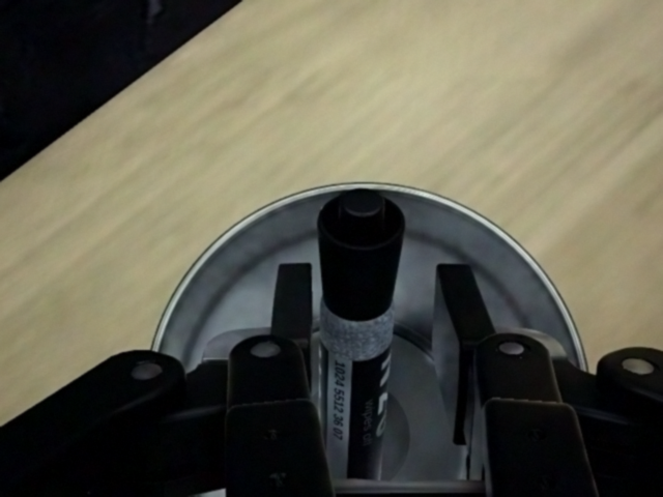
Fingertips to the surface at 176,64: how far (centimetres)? approximately 17.5 cm
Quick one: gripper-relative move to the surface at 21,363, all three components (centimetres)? 11.6 cm to the left, 6.2 cm down and 8.1 cm forward
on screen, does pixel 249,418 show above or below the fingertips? below
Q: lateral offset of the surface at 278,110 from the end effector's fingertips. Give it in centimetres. 3.0 cm to the left
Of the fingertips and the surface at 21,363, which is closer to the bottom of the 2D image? the surface at 21,363
